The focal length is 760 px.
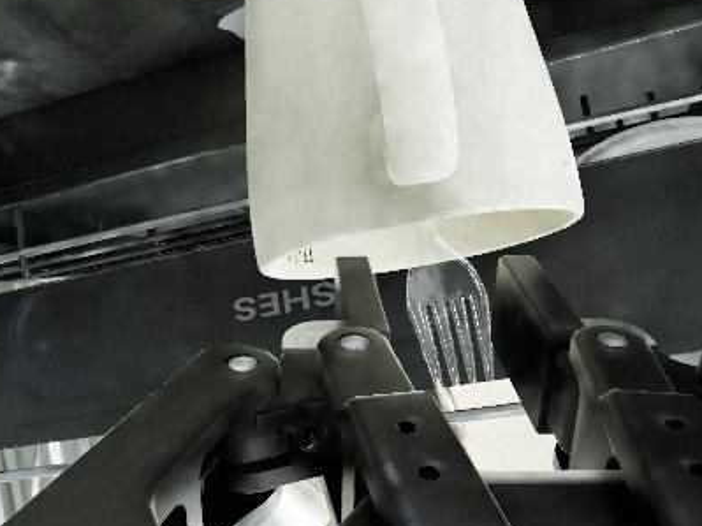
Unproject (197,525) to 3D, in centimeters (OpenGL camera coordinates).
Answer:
(-2.1, -3.7, -10.3)

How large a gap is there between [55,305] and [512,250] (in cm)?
19.8

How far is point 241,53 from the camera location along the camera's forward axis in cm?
31.3

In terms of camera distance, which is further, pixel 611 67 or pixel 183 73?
pixel 611 67

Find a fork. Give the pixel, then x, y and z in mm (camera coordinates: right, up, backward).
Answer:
(440,264), at (30, -1, -263)

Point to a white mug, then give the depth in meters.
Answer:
(379,118), 0.182 meters

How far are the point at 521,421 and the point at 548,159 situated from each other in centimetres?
27.2

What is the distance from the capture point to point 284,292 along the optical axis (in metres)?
0.30

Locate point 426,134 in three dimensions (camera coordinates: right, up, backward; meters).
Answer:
(0.014, 0.025, -0.150)

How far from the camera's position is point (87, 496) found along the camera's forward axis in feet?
0.28

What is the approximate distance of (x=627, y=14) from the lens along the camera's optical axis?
27.2cm

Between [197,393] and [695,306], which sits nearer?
[197,393]

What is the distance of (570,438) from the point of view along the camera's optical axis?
131mm

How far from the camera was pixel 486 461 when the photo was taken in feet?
1.50

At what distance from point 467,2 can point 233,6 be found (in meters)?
0.12

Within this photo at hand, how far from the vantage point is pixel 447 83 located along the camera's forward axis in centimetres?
14.8

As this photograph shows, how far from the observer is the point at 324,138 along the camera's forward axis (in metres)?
0.19

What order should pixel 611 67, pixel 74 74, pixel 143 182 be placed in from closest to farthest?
1. pixel 74 74
2. pixel 611 67
3. pixel 143 182

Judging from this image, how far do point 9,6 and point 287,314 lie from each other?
0.493ft
